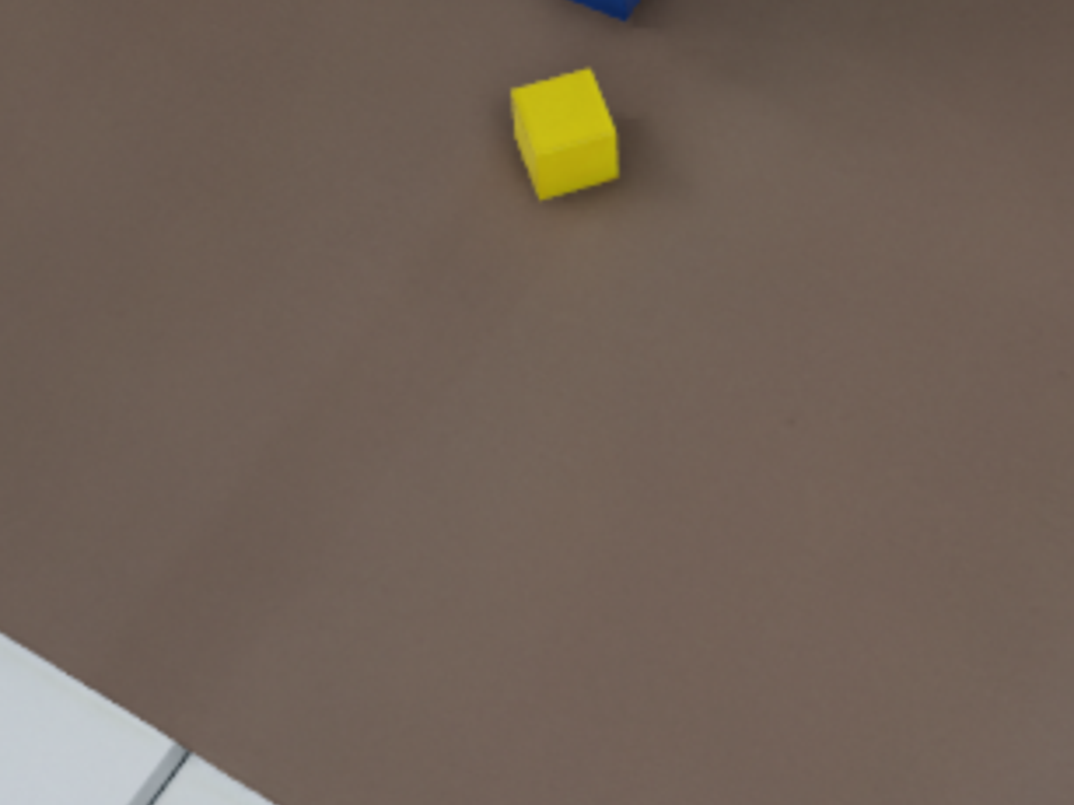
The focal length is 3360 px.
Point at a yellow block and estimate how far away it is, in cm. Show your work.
Position in the image: (568, 117)
Endpoints: (549, 81), (581, 188)
Size in the image = sqrt((581 - 549)**2 + (188 - 81)**2) = 112 px
Real size ~ 6.6 cm
Distance from the camera = focal length * real size / size in the image = 3360 * 6.6 / 112 = 198.0 cm
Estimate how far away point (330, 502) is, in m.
1.850
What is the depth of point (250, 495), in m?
1.851
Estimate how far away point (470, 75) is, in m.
2.014
